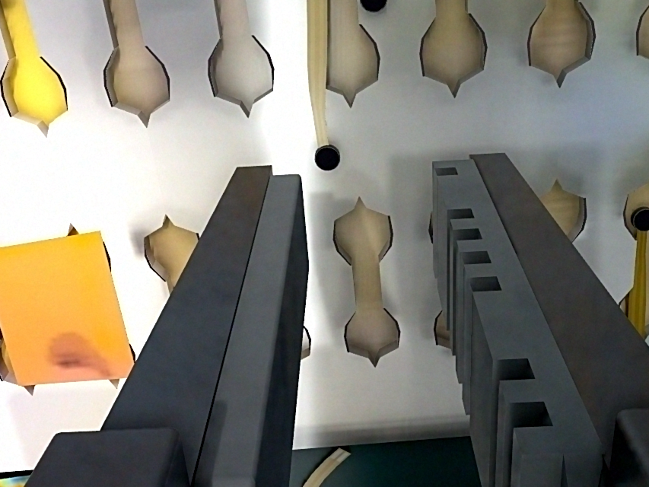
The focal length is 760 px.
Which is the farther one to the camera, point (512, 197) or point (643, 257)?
point (643, 257)

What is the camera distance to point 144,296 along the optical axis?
0.409ft

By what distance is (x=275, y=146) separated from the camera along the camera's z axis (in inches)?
4.44

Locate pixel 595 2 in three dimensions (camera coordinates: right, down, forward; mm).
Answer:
(37, -33, 103)

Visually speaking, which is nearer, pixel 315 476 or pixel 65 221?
pixel 65 221

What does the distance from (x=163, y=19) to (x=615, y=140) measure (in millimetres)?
67

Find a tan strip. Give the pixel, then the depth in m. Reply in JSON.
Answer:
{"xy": [331, 463], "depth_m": 0.149}

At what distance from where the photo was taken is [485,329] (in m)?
0.047

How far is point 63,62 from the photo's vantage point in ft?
0.354

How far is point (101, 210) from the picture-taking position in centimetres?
11.8

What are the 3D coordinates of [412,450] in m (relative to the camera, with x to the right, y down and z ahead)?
(0.017, 0.041, 0.149)

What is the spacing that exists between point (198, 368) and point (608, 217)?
0.089 metres

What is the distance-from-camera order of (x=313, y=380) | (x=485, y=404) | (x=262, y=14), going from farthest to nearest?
(x=313, y=380), (x=262, y=14), (x=485, y=404)

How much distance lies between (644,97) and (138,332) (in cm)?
8.7

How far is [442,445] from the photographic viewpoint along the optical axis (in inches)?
5.85

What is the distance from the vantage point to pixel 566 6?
0.106 meters

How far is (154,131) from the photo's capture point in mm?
112
